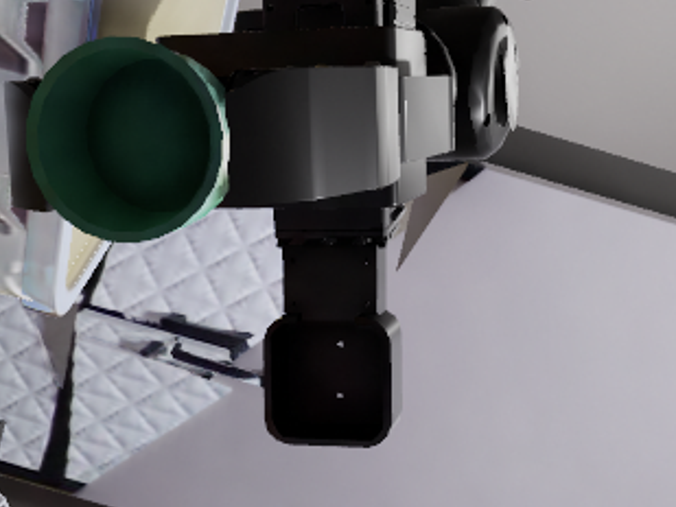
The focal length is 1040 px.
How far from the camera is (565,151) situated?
4.081 ft

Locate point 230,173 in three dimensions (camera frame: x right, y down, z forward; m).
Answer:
(-0.021, -0.016, 0.203)

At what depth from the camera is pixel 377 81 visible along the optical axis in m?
0.228

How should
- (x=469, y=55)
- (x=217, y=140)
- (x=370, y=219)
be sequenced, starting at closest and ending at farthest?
(x=217, y=140) < (x=370, y=219) < (x=469, y=55)

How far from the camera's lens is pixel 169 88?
21.6 centimetres

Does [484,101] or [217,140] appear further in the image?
[484,101]

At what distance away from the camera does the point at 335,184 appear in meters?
0.218

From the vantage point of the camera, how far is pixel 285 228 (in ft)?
1.255

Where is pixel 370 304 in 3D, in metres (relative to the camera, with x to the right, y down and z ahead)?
(0.012, 0.019, 0.383)

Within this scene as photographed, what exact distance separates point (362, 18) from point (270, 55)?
7.0 cm

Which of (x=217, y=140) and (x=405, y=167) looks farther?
(x=405, y=167)

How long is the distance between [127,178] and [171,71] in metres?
0.025

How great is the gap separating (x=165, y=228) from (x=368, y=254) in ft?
0.610

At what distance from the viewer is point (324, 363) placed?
406 millimetres

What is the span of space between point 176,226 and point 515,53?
1.172 feet

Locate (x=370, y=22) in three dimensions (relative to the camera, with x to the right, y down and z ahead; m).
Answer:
(0.012, -0.082, 0.364)

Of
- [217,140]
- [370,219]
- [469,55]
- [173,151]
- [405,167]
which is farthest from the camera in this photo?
[469,55]

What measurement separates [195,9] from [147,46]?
54.5 cm

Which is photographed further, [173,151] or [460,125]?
[460,125]

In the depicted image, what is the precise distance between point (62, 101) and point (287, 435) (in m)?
0.208

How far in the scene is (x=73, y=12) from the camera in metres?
0.451

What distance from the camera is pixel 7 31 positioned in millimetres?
468

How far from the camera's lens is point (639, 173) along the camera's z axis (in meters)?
1.247
